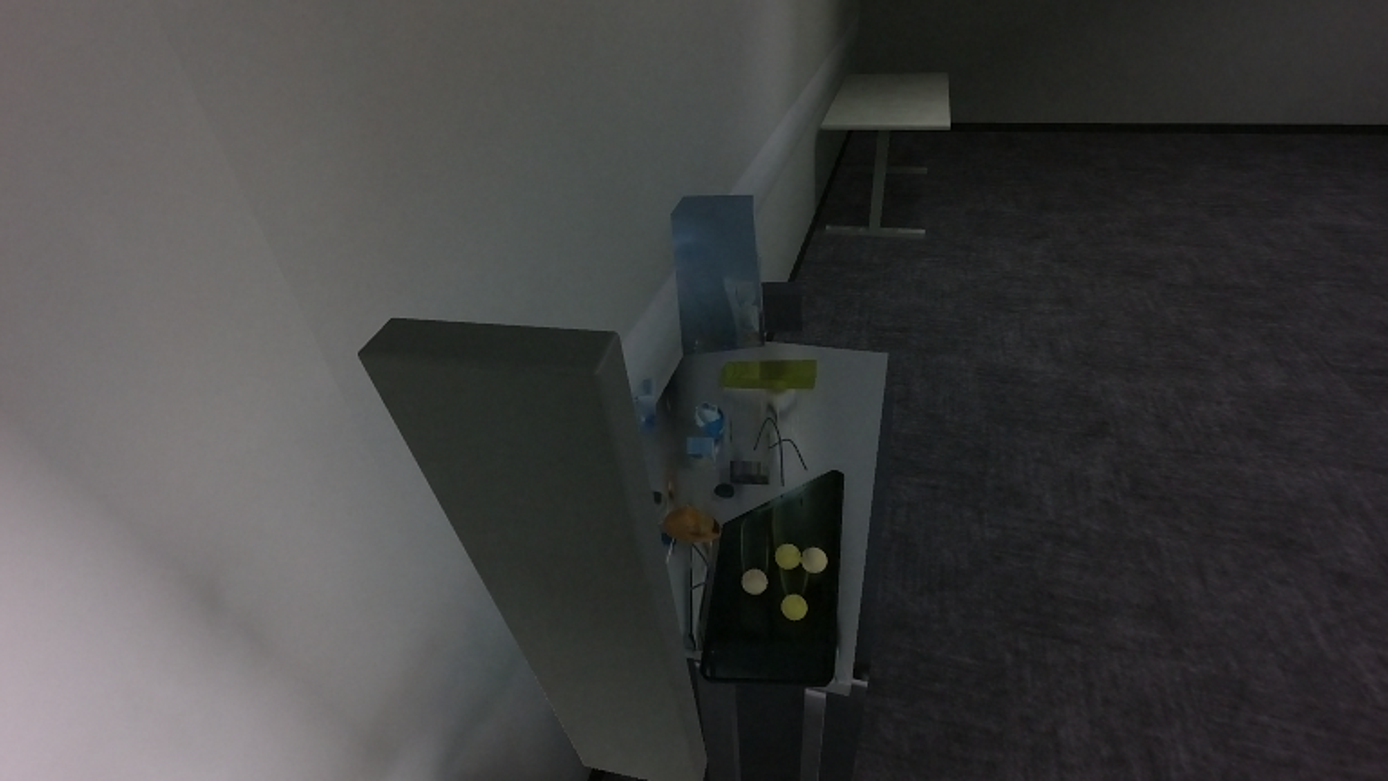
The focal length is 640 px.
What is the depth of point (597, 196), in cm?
128.4
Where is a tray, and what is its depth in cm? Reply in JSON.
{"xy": [815, 517], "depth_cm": 139.5}
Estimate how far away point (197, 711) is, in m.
0.616
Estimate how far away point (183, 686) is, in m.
0.599
